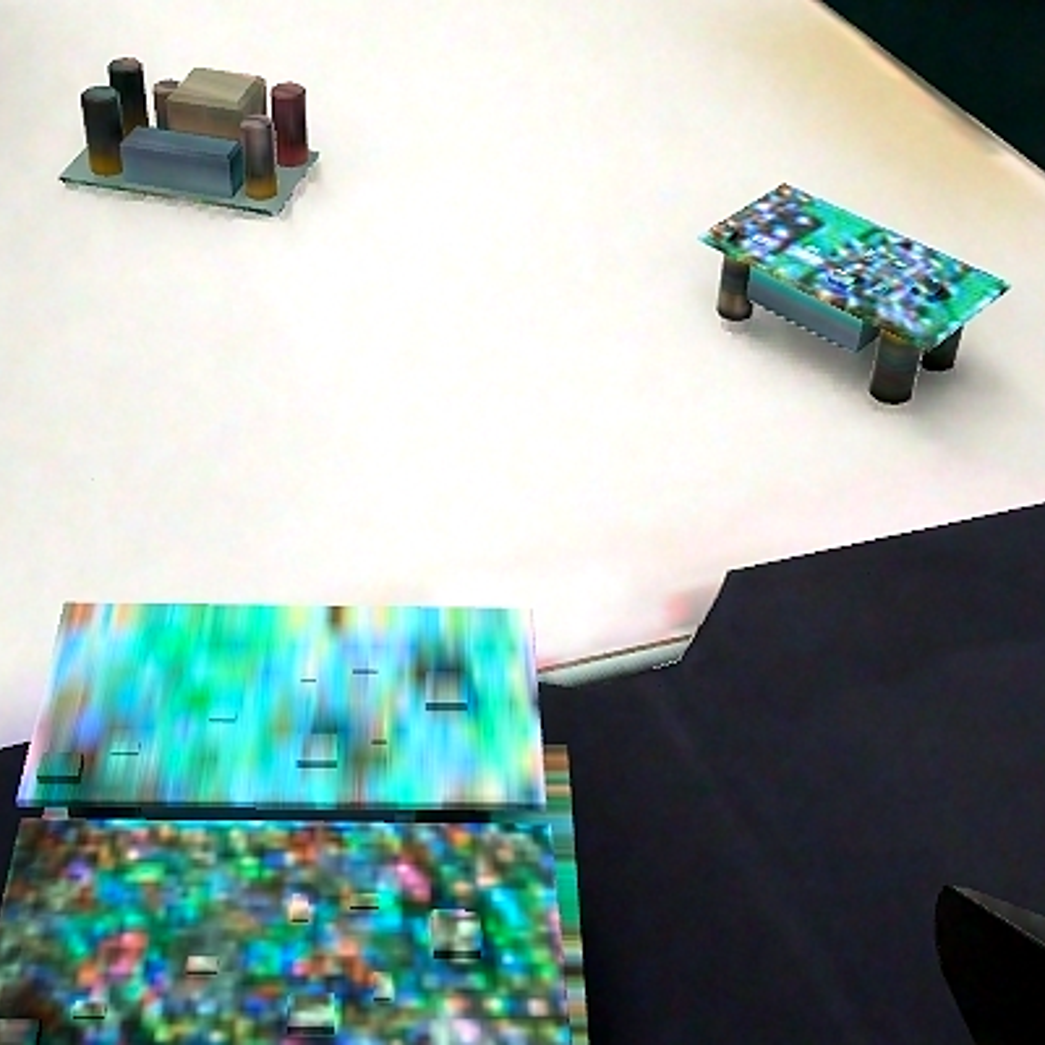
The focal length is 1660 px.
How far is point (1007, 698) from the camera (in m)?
0.27
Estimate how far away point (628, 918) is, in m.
0.24
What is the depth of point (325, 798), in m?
0.19
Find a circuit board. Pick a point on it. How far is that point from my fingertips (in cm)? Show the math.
Where the fingertips would meet: at (442, 897), depth: about 13.8 cm
Circuit board: at (205, 142), depth: about 42.5 cm
Ahead = object depth - fingertip depth = 42.5 - 13.8 = 28.7 cm
Right of the fingertips: about -6.1 cm
Down from the fingertips: about -12.9 cm
Straight-line distance = sqrt(ahead^2 + right^2 + down^2) = sqrt(28.7^2 + (-6.1)^2 + (-12.9)^2) = 32.1 cm
